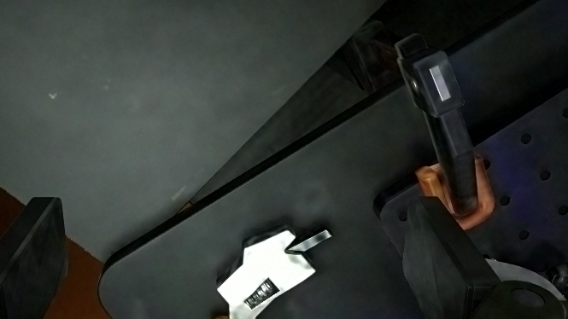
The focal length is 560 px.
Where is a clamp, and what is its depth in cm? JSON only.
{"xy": [455, 147], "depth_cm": 25.8}
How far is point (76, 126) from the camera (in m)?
0.298
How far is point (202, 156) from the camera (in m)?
0.309
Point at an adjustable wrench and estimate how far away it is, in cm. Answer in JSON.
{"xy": [284, 270], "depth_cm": 30.3}
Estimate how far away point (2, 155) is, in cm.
29.8
